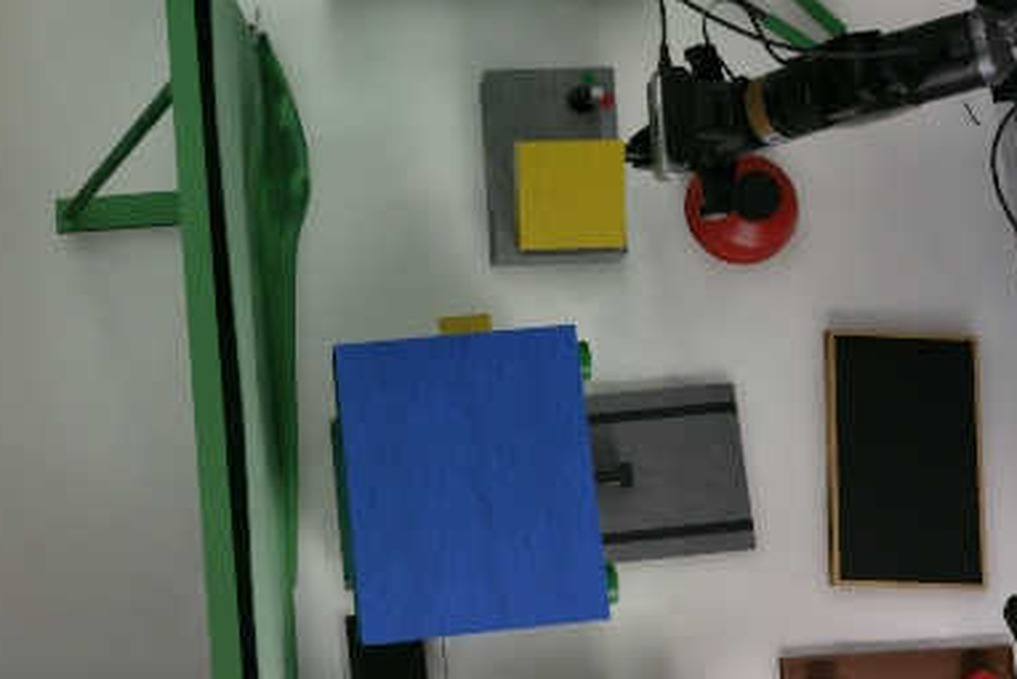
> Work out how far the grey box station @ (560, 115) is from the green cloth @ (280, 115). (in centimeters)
26 centimetres
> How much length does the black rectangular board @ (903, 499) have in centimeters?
23 centimetres
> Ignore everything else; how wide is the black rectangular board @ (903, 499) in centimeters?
14 centimetres
